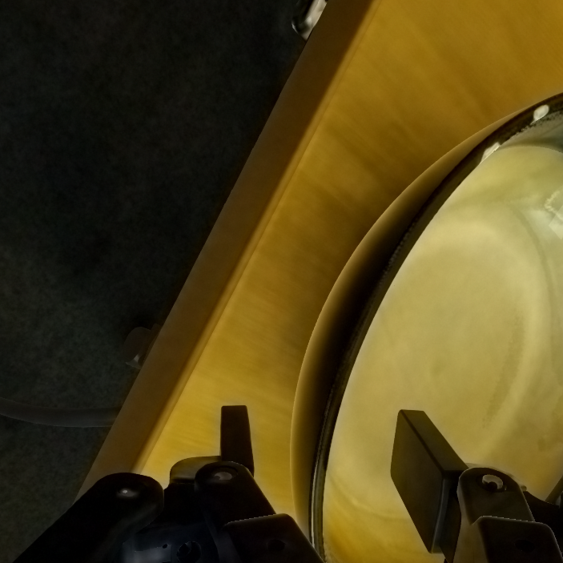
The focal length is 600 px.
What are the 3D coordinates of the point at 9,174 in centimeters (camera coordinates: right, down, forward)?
(-37.6, -14.7, 82.7)

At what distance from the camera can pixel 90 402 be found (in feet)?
3.13

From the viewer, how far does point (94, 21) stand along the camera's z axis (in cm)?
86.4

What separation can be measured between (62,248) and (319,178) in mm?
756

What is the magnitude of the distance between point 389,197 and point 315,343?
8.4 cm

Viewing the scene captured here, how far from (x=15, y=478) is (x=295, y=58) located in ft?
2.71

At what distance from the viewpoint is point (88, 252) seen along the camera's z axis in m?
0.91

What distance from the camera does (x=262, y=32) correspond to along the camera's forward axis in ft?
3.35

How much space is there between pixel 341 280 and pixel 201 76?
0.87 meters

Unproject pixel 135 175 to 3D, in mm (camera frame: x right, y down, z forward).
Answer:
(-225, -159, 935)

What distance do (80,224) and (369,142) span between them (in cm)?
75.3

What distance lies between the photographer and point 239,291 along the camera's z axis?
200 millimetres

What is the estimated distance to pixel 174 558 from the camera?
0.366 ft

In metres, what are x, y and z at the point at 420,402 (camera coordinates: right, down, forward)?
(0.056, 0.049, 0.245)

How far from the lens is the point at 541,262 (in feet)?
0.86

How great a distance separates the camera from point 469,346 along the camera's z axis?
255 millimetres

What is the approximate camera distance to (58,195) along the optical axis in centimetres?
87.1
